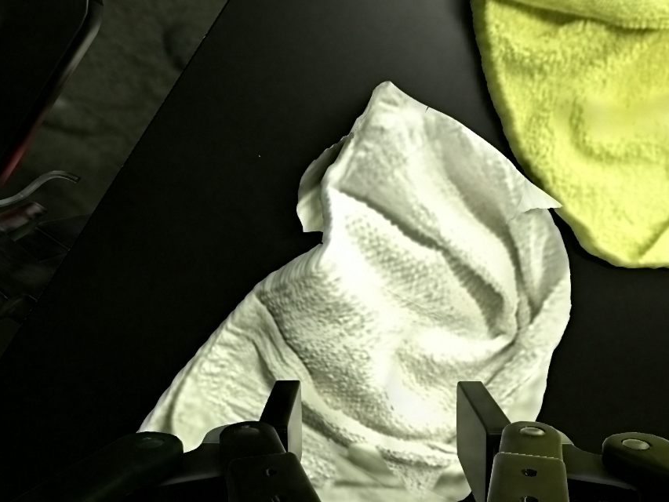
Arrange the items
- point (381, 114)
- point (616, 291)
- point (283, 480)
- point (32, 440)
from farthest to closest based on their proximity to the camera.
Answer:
point (32, 440)
point (616, 291)
point (381, 114)
point (283, 480)

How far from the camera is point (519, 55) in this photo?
0.333m

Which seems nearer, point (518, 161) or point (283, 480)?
point (283, 480)

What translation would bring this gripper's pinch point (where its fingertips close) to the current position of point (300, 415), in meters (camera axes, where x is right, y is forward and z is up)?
(-0.022, -0.006, 0.001)

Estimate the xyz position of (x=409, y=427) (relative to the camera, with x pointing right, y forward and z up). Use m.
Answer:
(0.041, 0.344, -0.097)

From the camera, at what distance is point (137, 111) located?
107.3 cm

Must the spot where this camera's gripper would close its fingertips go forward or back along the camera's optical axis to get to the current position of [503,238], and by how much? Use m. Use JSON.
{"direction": "forward", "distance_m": 0.155}

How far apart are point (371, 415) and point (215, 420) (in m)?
0.089

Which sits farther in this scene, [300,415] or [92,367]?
[92,367]

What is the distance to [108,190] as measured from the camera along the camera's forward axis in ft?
1.213

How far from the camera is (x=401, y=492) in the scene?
362mm

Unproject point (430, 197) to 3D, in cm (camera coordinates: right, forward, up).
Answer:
(5.0, 32.4, 2.8)

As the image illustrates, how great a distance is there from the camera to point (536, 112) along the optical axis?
338mm

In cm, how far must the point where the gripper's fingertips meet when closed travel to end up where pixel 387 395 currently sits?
17.1

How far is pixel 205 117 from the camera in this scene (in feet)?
1.188

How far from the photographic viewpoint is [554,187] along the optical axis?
34.8 centimetres

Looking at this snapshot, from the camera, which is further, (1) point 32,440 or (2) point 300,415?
(1) point 32,440

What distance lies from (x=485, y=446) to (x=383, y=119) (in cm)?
21.5

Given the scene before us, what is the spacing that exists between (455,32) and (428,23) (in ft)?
0.052

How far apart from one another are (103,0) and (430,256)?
0.943 m

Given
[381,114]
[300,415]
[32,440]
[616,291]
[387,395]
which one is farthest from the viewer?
[32,440]

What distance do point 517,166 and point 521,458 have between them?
27.8cm

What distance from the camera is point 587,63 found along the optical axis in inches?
12.69

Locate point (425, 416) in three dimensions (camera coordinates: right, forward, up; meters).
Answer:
(0.049, 0.341, -0.090)

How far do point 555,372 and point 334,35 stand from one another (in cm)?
23.5

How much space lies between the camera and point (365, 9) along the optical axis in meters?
0.351

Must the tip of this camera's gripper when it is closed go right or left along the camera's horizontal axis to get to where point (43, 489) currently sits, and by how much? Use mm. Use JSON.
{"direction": "left", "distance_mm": 60}
